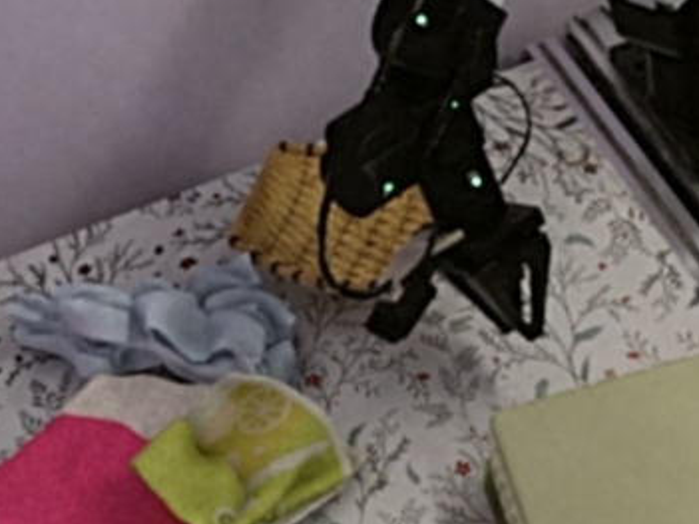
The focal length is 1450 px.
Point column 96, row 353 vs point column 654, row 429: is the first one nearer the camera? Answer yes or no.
No.
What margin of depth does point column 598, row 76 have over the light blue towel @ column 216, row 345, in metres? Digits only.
0.26
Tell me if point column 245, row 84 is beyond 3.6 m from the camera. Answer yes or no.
No.
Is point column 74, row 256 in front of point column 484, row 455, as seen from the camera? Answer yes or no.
No.
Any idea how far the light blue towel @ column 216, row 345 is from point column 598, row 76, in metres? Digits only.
0.51
